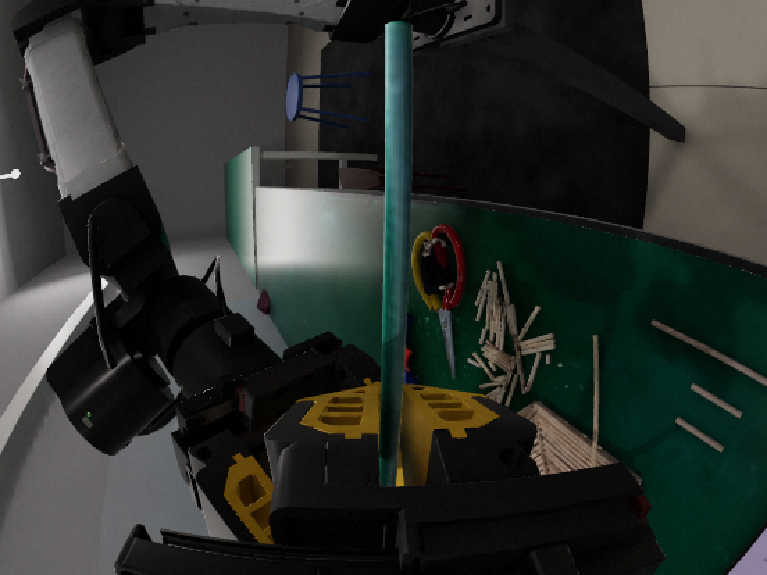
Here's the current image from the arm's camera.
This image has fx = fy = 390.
Which way should I jog the tool to line it up with the long light wooden stick seen at (x=700, y=347), left or right? Answer: right
In the approach direction, what's the distance between the fingertips and the long light wooden stick seen at (x=700, y=347), in meters? Answer: 0.051
